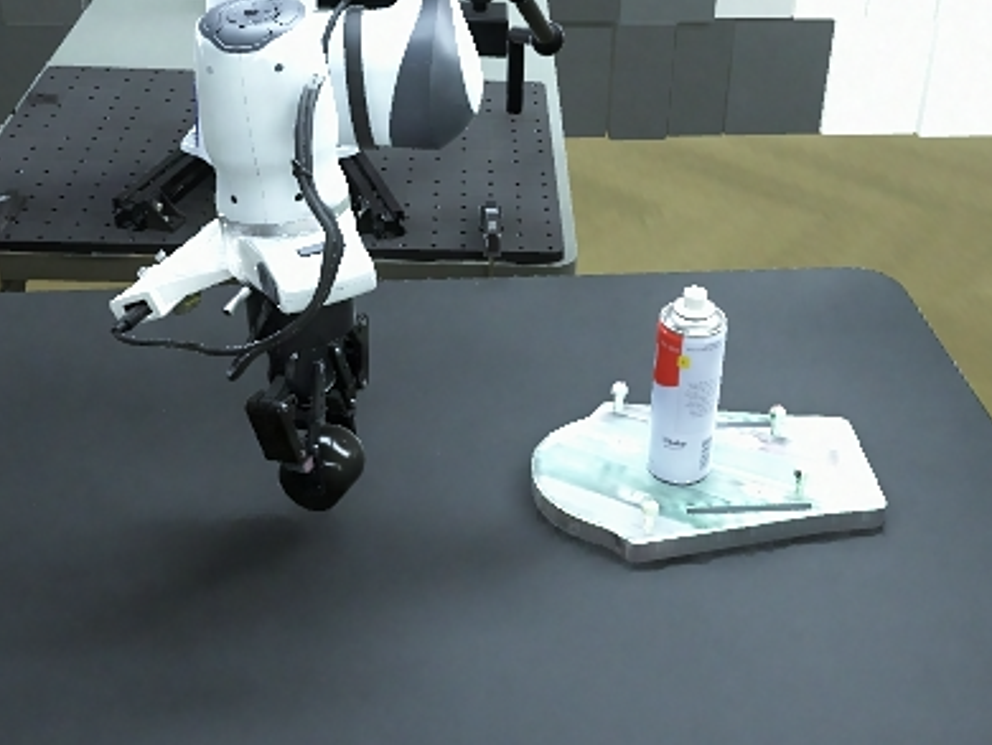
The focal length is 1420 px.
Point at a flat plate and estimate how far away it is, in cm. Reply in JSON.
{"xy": [759, 481], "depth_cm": 114.5}
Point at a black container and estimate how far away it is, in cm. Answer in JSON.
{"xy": [334, 458], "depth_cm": 104.3}
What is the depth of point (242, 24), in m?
0.89
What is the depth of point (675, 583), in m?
1.06
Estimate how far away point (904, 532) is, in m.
1.13
